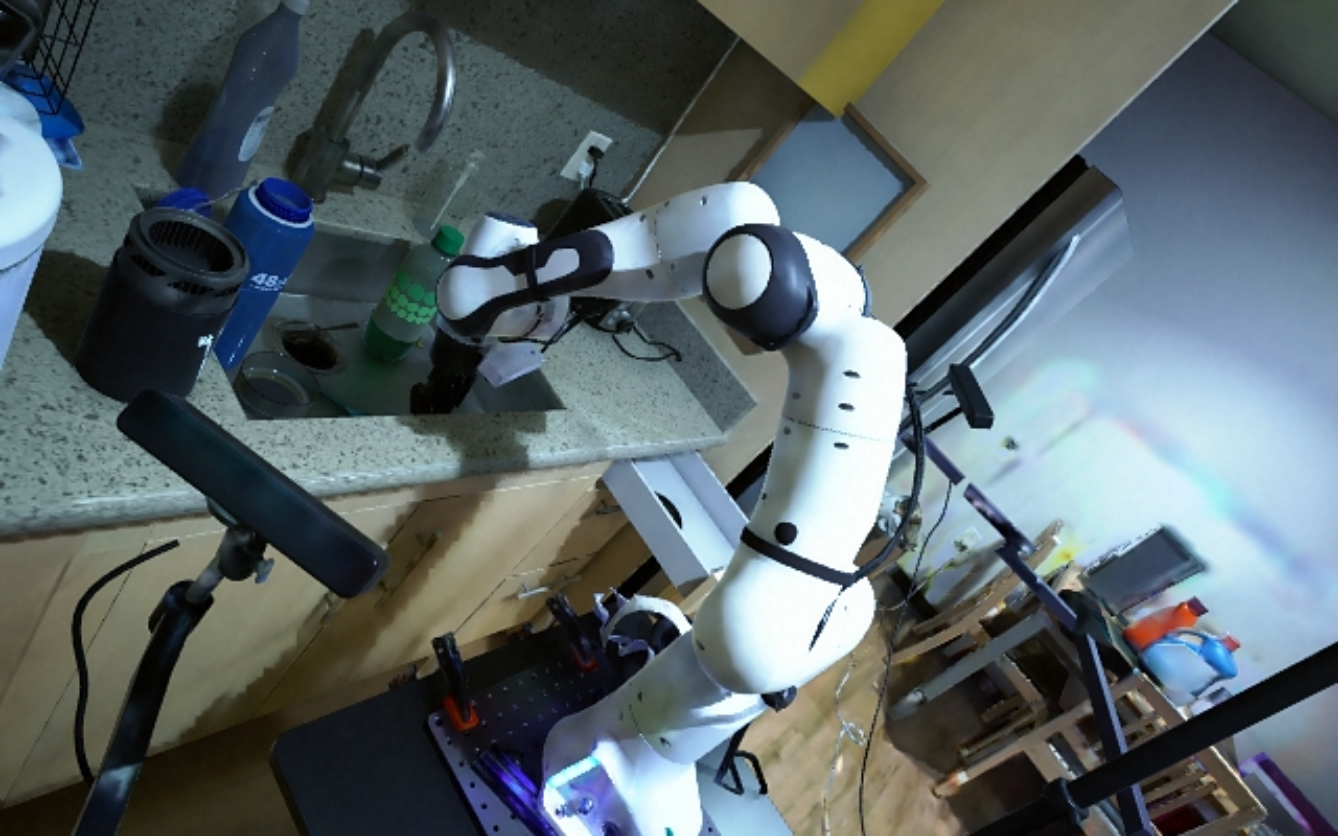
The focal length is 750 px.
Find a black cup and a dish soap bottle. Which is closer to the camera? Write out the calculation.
Black cup: at (176, 333), depth ≈ 70.0 cm
Dish soap bottle: at (228, 166), depth ≈ 100.2 cm
Compare the depths: 70.0 < 100.2
Answer: black cup
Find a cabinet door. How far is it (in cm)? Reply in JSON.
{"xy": [456, 542], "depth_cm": 125.2}
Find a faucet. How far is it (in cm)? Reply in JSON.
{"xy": [320, 153], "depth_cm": 113.7}
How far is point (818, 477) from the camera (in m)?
0.68
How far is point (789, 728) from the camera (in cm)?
248.5
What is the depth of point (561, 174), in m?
1.57
